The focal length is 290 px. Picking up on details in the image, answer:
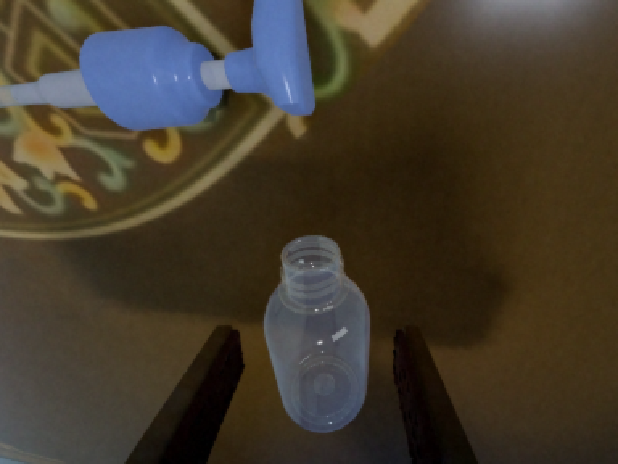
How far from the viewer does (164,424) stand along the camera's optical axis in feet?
0.220

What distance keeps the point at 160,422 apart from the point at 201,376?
13 millimetres

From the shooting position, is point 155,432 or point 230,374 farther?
point 230,374

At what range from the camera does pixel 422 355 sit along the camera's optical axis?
7.9 centimetres

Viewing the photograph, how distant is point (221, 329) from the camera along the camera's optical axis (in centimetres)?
9.7

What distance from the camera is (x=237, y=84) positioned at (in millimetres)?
64

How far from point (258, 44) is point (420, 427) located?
85 millimetres

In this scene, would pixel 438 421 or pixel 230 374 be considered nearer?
pixel 438 421

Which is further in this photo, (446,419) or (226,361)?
(226,361)

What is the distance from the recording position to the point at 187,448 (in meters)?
0.066

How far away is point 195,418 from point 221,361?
16 mm

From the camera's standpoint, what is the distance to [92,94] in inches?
2.61

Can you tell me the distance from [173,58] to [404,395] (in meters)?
0.098

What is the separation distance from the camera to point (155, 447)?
2.46 inches

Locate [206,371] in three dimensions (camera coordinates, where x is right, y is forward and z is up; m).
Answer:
(-0.026, 0.081, -0.037)

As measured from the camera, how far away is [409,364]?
0.077 m

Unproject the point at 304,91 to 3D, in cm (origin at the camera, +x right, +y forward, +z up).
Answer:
(-0.1, 6.1, 2.9)

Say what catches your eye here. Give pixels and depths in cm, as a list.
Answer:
- blue pump cap (150, 84): 6.2 cm
- clear small bottle (308, 348): 8.0 cm
